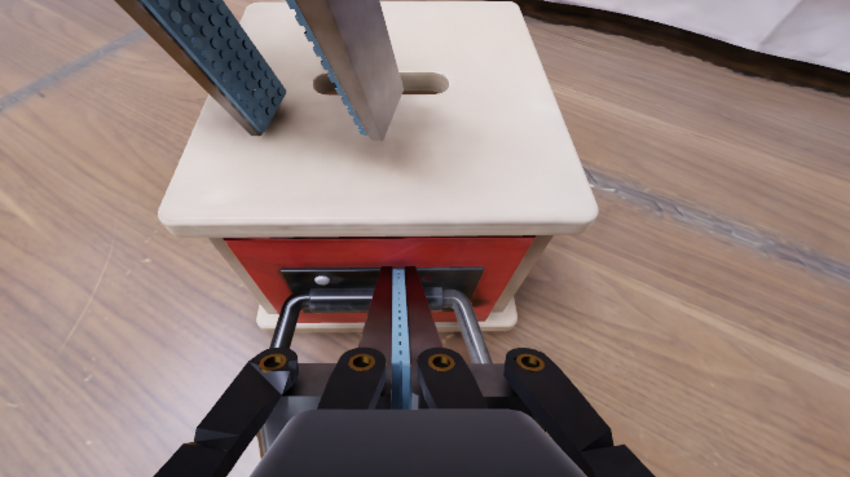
tool tip to pixel column 842, row 13, distance please -> Close to 43.2 centimetres.
What is the projected distance from the fingertips to pixel column 577, row 304 along the approach direction? -> About 6.2 centimetres.
Sideways distance, fingertips to pixel column 577, row 304? -> Should be 11.0 centimetres right.
Which way, up or down in its own camera frame, should the end effector shift to point directly at pixel column 577, row 304? -> Move the hand down.
